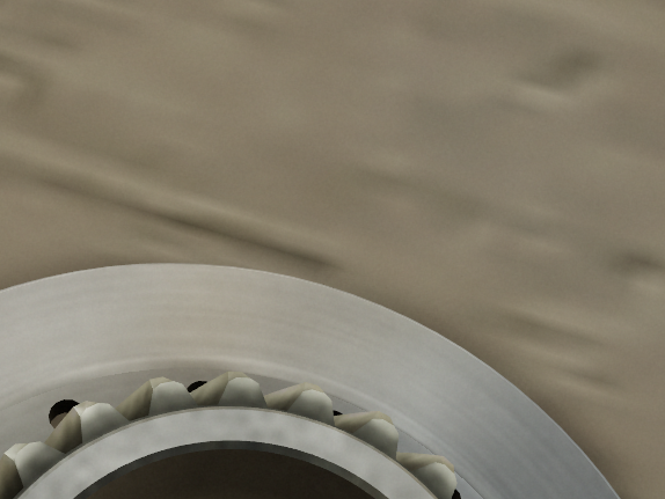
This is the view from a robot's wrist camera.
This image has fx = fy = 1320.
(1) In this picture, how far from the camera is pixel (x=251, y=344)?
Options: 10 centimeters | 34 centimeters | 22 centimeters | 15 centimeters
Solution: 15 centimeters
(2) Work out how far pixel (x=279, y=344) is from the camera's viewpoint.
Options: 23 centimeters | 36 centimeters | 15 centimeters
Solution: 15 centimeters
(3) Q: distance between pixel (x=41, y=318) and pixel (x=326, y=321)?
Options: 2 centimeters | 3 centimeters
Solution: 3 centimeters
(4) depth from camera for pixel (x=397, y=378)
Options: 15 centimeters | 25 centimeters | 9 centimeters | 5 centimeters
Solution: 15 centimeters
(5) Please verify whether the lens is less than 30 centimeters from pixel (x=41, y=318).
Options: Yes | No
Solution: Yes
